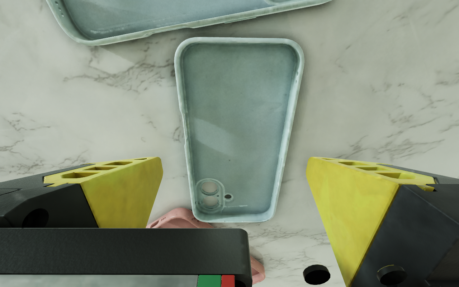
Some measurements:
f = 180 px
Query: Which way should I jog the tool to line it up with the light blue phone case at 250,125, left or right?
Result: right
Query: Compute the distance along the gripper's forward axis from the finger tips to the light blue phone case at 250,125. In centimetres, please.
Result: about 2.2 centimetres
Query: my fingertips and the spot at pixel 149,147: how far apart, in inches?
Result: about 2.8 inches
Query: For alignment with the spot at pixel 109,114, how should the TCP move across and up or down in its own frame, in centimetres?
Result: left: 8.8 centimetres / up: 2.5 centimetres
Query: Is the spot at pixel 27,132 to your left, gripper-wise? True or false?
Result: true
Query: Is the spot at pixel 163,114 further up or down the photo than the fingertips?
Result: up
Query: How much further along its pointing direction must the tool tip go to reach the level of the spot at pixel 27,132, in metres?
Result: about 0.026 metres
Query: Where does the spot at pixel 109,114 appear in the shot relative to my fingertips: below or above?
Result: above
